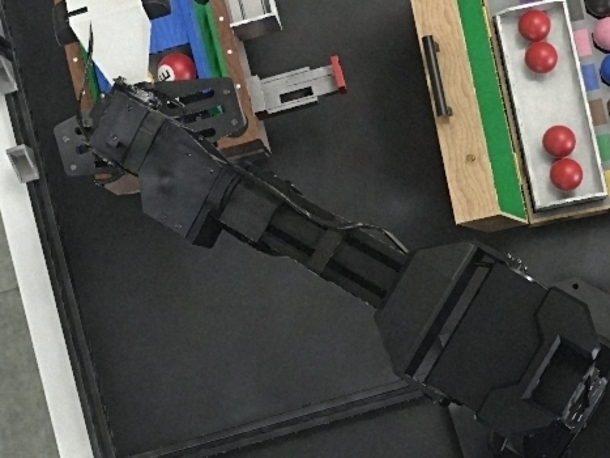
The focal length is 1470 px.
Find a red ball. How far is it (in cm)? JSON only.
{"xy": [559, 138], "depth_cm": 131.0}
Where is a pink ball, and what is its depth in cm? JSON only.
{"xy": [609, 39], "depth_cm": 132.3}
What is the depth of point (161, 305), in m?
1.41
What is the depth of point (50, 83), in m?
1.45
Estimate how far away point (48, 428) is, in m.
2.16
